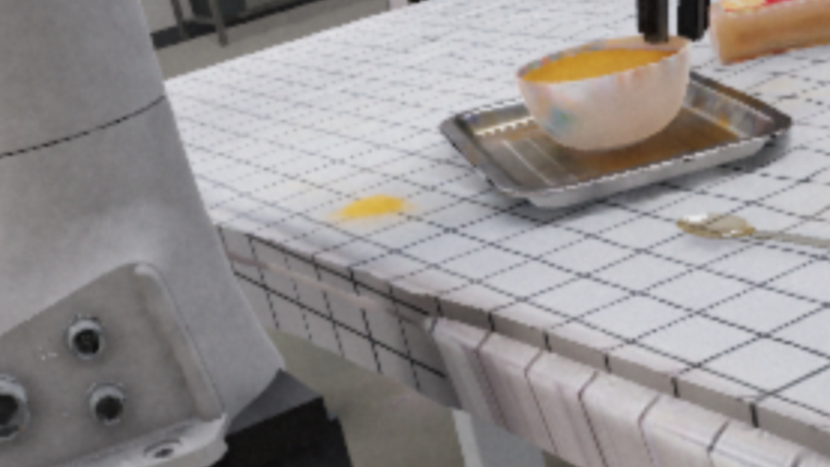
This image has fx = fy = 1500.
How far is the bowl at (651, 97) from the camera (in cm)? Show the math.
Real size ≈ 10.4 cm
Edge pixels: (527, 108), (688, 81)
Size in the image = √((688 − 527)² + (108 − 81)²) = 163 px
Depth = focal length × real size ÷ size in the image = 1500 × 10.4 ÷ 163 = 95.7 cm
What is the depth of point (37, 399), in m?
0.62
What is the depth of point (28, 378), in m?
0.61
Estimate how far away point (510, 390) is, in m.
0.75
